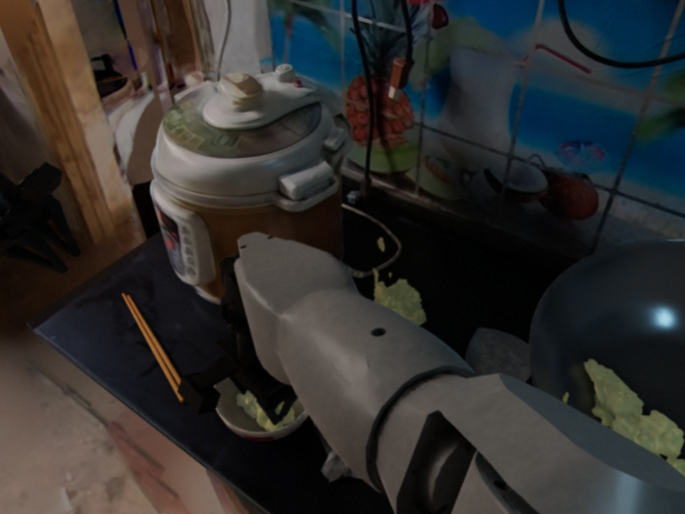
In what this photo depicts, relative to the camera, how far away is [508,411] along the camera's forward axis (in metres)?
0.32

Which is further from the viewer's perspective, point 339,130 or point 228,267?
point 339,130

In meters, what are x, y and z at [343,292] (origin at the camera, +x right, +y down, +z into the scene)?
(0.000, 0.028, 0.504)

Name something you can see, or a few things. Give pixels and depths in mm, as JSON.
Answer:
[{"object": "black cable", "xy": [578, 46], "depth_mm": 684}]

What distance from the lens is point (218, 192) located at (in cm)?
78.5

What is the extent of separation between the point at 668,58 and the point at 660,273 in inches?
8.89

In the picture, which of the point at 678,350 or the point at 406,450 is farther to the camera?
the point at 678,350

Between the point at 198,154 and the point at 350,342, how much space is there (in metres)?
0.45

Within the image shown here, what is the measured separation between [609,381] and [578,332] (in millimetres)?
56

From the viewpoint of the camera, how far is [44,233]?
2.620ft

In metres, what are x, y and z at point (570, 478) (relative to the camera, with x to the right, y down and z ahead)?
(0.095, 0.093, 0.268)

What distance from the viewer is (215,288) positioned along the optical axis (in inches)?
35.00

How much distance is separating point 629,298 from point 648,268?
37 mm

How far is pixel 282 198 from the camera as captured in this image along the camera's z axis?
784 millimetres

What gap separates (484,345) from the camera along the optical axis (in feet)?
2.88

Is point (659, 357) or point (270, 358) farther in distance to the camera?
point (659, 357)

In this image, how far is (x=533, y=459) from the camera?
0.929 feet

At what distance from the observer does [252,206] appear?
0.79 metres
